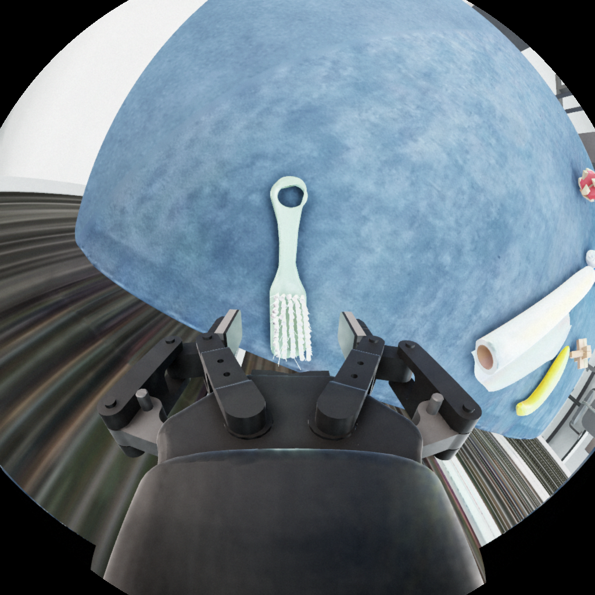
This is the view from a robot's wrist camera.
the white paper roll located at [533, 339] distance to camera	18.9 cm.
the green brush located at [291, 331] distance to camera	19.2 cm.
the yellow banana located at [544, 386] distance to camera	26.3 cm.
the point at [134, 412] distance to camera	6.3 cm.
